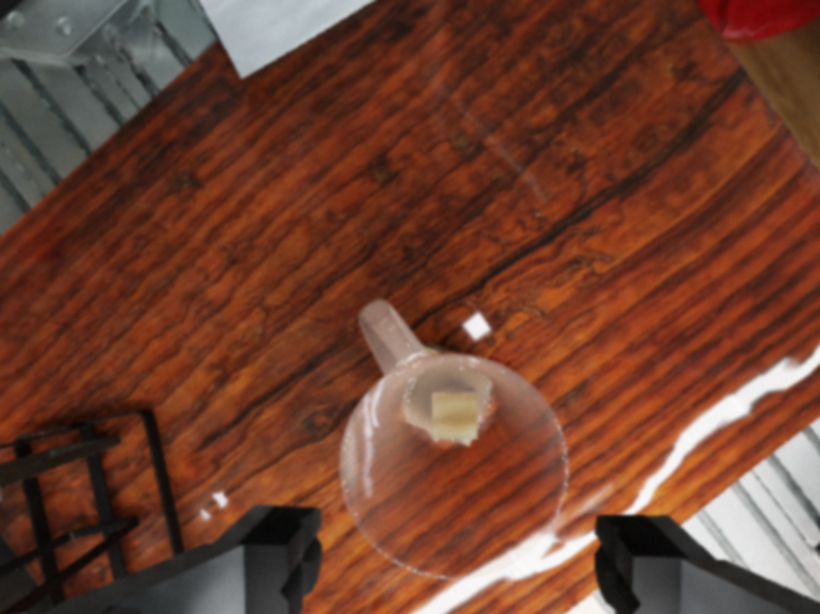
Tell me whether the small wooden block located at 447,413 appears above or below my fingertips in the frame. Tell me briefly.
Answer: The small wooden block located at 447,413 appears above the fingertips in the frame.
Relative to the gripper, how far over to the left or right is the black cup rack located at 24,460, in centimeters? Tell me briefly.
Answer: Something like 36.8 cm left.
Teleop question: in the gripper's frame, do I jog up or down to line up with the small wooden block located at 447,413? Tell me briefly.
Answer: Move down.
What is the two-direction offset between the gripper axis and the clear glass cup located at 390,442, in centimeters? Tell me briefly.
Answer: You'd move 3.6 cm left and 1.7 cm down.
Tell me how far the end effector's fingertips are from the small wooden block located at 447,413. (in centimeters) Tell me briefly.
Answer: Approximately 15.2 cm.
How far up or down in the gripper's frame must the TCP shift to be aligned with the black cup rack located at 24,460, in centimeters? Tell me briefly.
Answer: It's 6.9 cm down.
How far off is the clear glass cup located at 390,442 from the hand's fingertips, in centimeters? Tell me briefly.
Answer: Looks like 12.1 cm.
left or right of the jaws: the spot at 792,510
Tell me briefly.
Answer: Right, judging by the image.
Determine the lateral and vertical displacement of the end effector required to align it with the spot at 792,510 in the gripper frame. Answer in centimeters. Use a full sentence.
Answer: It's 30.6 cm right and 12.3 cm down in the gripper's frame.
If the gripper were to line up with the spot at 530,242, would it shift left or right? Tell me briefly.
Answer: Hmm, right.
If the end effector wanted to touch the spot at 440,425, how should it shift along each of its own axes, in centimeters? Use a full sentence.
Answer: The gripper should go 0.9 cm left, 1.9 cm down and 15.1 cm forward.
